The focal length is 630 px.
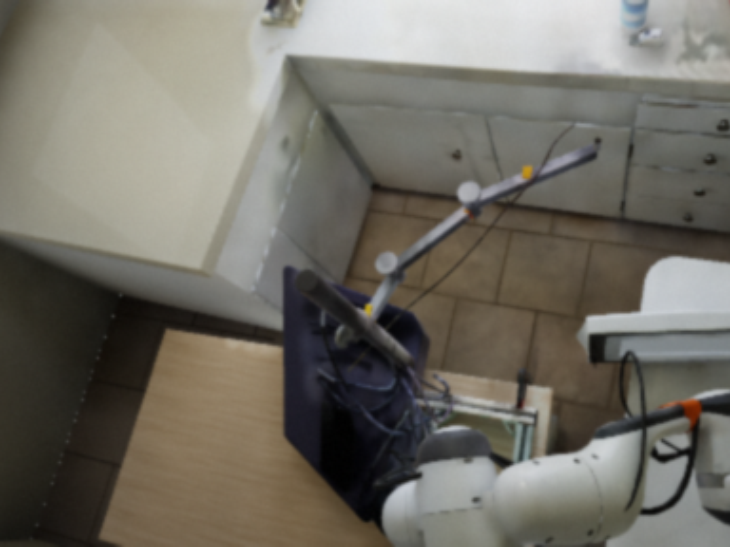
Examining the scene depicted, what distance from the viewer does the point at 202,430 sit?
5.869ft

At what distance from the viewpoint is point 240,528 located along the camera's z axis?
1.654m

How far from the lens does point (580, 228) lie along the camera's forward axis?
7.866ft

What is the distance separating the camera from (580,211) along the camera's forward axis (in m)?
2.343

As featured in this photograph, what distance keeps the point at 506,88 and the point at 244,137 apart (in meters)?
0.763

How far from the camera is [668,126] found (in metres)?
1.687

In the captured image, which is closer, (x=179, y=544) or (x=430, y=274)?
(x=179, y=544)

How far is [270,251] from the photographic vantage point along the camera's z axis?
6.669 feet

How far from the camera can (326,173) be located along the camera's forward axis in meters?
2.280

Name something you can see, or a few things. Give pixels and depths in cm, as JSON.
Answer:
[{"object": "dark navy container", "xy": [307, 344], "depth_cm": 166.1}]

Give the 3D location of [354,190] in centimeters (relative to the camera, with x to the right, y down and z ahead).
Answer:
(-4.1, -33.1, 252.2)

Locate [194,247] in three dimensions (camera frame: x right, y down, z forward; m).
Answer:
(-0.457, -0.069, 1.728)

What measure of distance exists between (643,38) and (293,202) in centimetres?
115.6

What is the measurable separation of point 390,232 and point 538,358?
0.818 meters

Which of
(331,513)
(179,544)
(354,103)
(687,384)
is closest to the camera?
(687,384)

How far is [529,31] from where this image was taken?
65.04 inches

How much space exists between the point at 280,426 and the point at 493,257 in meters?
1.164

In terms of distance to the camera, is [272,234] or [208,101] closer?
[208,101]
